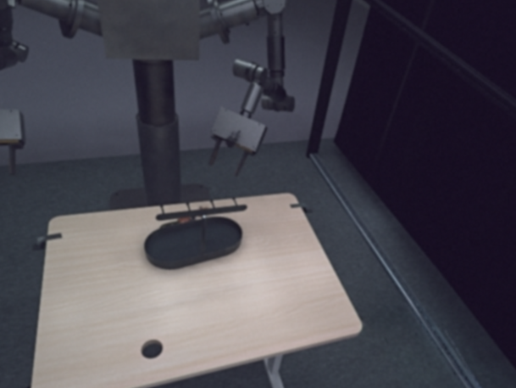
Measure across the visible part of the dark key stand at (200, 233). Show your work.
Real size ~ 29.6 cm
Edge pixels: (144, 239), (242, 230)
Size in pixels = sqrt((242 - 144)**2 + (239 - 230)**2) = 98 px
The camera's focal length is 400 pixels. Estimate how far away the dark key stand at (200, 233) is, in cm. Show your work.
Distance = focal length * real size / size in pixels = 400 * 29.6 / 98 = 120.8 cm
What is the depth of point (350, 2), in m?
2.33
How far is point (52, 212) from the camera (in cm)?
224.7
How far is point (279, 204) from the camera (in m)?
1.43
